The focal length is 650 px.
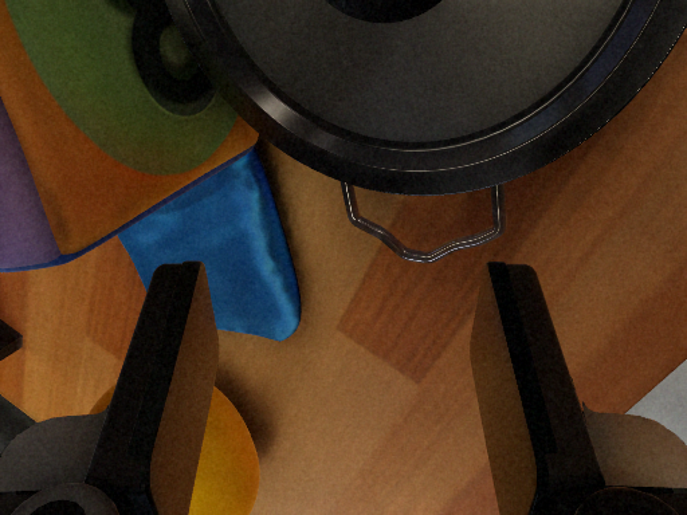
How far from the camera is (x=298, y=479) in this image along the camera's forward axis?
25.1 centimetres

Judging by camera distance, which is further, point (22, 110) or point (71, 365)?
point (71, 365)

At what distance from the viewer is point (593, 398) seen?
17.2 cm

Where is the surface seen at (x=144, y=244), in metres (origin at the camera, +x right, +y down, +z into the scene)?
(-0.064, -0.004, 0.211)

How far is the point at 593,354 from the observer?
0.542 ft

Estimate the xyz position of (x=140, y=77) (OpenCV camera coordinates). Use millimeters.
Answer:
(-40, -35, 128)

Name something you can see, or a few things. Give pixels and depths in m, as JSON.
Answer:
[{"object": "small silver pot", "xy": [413, 254], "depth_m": 0.142}]

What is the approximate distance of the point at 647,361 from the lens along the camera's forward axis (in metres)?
0.16

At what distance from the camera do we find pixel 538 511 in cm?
7.4

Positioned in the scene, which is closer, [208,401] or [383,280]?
[208,401]

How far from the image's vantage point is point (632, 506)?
65 mm

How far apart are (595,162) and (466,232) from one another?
3.6 centimetres

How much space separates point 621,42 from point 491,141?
2.6 cm

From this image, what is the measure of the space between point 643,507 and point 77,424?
6.3 centimetres

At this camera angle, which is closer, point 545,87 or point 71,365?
point 545,87

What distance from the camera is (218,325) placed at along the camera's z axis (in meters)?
0.22

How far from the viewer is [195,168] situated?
0.14m

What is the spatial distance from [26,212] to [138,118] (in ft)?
0.09
